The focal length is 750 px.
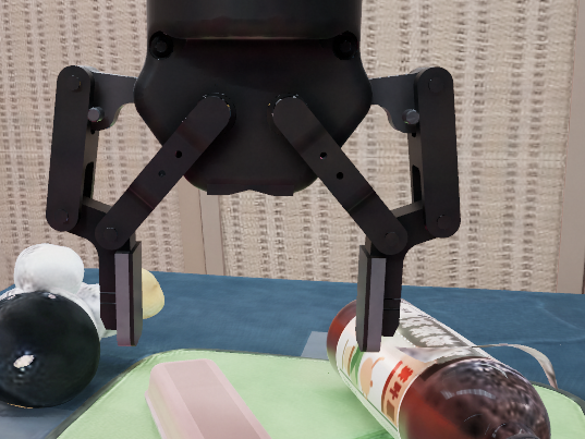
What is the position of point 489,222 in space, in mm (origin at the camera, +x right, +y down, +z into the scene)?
(257, 5, 1028)

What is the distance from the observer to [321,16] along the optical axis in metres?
0.24

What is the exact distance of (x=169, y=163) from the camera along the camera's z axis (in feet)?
0.85

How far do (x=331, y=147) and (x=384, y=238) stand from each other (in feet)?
0.13

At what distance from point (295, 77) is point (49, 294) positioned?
0.891 ft

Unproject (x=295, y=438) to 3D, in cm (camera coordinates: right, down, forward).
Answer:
(0.2, 12.2, 41.7)

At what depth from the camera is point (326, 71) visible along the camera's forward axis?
0.863ft

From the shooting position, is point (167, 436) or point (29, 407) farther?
point (29, 407)

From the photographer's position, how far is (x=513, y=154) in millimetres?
1007

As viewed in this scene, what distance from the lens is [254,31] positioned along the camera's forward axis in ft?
0.77

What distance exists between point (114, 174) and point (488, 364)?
89.3 centimetres

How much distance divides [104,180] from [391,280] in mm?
948

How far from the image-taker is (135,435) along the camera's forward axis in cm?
41.4

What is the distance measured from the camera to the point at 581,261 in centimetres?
99.8

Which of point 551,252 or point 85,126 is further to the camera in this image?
point 551,252

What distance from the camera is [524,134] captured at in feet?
3.28

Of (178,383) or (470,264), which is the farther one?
(470,264)

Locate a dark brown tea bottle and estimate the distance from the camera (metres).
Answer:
[434,382], 0.354 metres
